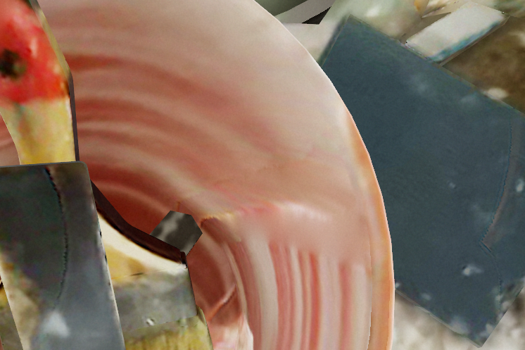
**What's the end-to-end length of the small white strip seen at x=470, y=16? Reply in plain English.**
The longest measurement of the small white strip seen at x=470, y=16 is around 6 centimetres.

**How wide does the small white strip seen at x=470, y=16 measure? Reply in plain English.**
To grasp the small white strip seen at x=470, y=16, the gripper must open about 3 centimetres.

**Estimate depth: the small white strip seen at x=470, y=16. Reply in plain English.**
Looking through the camera, the small white strip seen at x=470, y=16 is about 36 centimetres away.

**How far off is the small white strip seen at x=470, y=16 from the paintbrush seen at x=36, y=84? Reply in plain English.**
distance from the paintbrush seen at x=36, y=84 to the small white strip seen at x=470, y=16 is roughly 29 centimetres

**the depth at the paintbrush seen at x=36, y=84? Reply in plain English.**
By my estimate, the paintbrush seen at x=36, y=84 is 21 centimetres from the camera.

